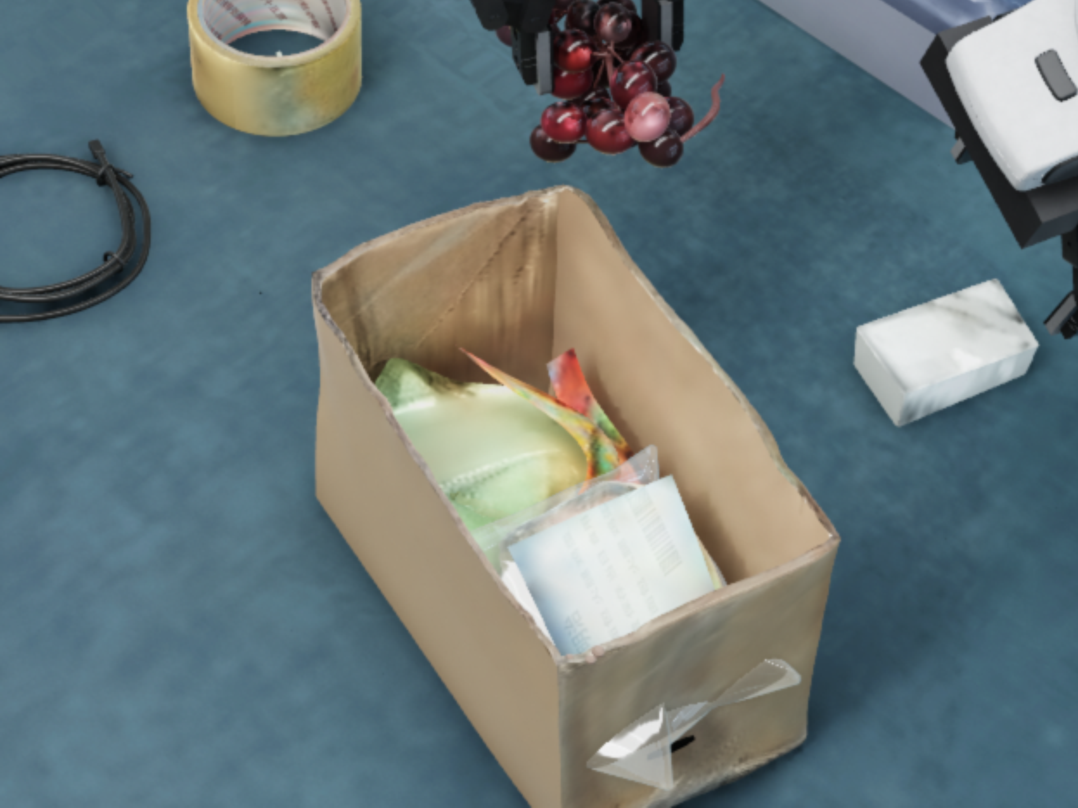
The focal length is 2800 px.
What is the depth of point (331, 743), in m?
1.259
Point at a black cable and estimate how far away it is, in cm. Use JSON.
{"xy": [23, 294], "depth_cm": 140.2}
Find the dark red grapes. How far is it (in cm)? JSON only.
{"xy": [660, 134], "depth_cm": 118.6}
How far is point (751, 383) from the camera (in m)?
1.415
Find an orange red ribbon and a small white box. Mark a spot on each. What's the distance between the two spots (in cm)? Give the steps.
Orange red ribbon: at (573, 419), depth ≈ 128.2 cm
Small white box: at (907, 357), depth ≈ 139.6 cm
Gap across the image ≈ 16.5 cm
Depth gap = 139.6 − 128.2 = 11.4 cm
Straight-line distance = √(gap across the image² + depth gap²) = √(16.5² + 11.4²) = 20.1 cm
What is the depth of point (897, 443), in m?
1.395
